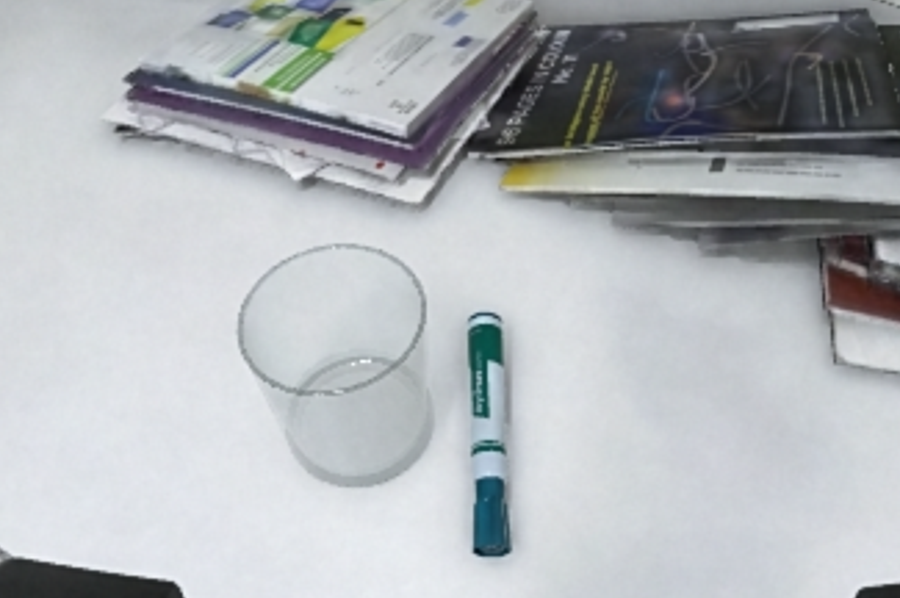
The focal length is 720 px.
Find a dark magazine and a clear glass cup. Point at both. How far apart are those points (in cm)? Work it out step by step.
Dark magazine: at (834, 65), depth ≈ 43.8 cm
Clear glass cup: at (372, 413), depth ≈ 29.2 cm
Offset in the image plane ≈ 35.9 cm
Depth offset = 43.8 - 29.2 = 14.6 cm
Straight-line distance = √(offset in the image plane² + depth offset²) = √(35.9² + 14.6²) = 38.8 cm
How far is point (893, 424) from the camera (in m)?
0.37
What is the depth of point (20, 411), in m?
0.36
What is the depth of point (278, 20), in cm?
53.4
